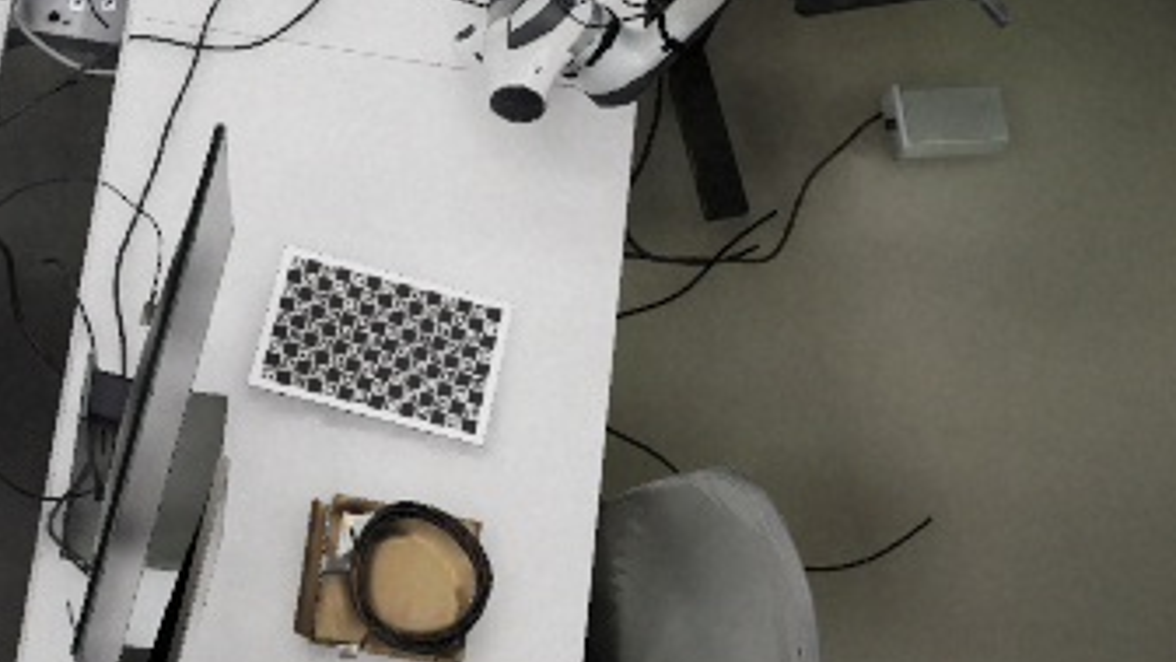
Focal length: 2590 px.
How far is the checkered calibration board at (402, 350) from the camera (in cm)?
326.5
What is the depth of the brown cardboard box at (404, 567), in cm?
314.3
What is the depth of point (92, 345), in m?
3.226
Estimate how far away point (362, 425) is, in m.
3.250
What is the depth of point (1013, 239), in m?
4.230
